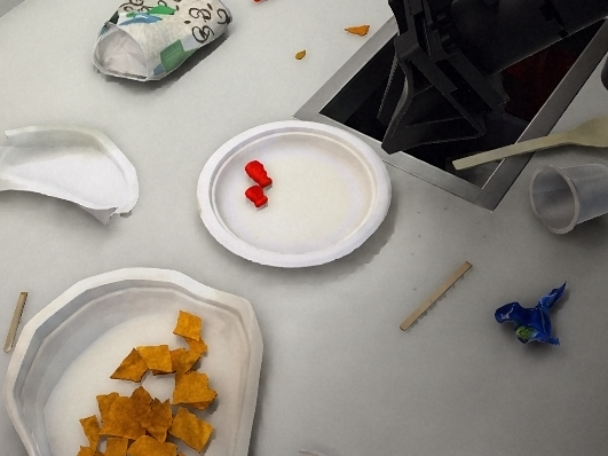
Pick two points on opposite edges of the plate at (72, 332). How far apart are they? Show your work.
Physical size ~ 16.4 cm
Edges: (10, 361), (262, 361)
Size in the image = 262 - 10 = 252 px
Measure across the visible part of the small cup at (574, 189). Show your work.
Physical size ~ 4.4 cm
Edges: (574, 166), (575, 225)
Size in the image = sqrt((575 - 574)**2 + (225 - 166)**2) = 59 px
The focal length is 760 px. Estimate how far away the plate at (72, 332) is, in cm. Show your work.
Distance = focal length * physical size / size in the image = 760 * 16.4 / 252 = 49.5 cm
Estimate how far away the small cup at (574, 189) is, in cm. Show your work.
Distance = focal length * physical size / size in the image = 760 * 4.4 / 59 = 56.7 cm
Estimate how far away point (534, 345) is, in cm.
50.2
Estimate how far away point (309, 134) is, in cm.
63.4
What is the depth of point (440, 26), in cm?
48.8
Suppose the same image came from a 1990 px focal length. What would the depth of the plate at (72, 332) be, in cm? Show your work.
Distance = focal length * physical size / size in the image = 1990 * 16.4 / 252 = 129.5 cm
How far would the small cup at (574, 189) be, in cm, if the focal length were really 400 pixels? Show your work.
Distance = focal length * physical size / size in the image = 400 * 4.4 / 59 = 29.8 cm
